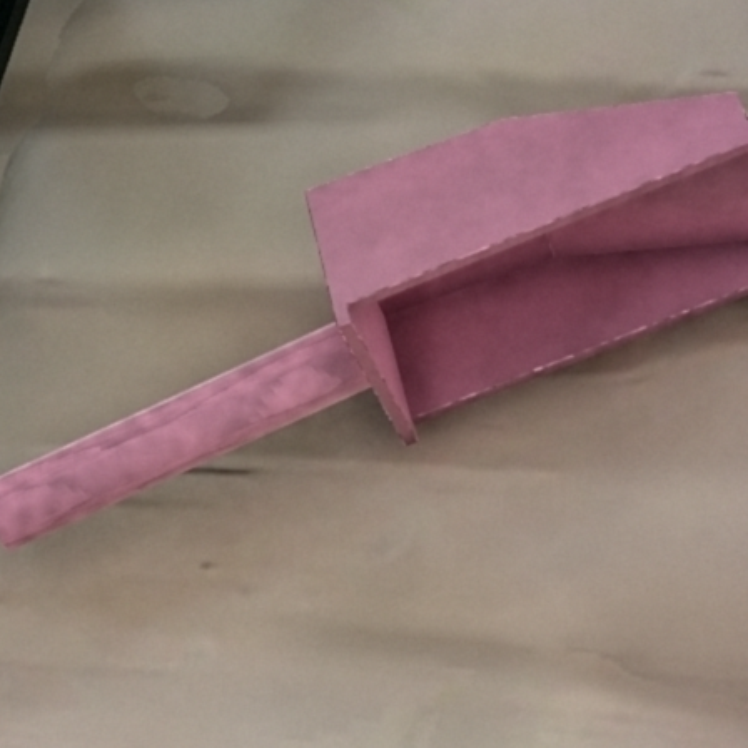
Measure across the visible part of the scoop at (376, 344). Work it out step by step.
True size ≈ 5.8 cm
Opposite edges: (318, 185), (412, 443)
Size in the image = √((412 - 318)² + (443 - 185)²) = 275 px
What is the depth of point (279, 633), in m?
0.393
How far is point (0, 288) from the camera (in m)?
0.468
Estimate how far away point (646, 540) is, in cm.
37.6
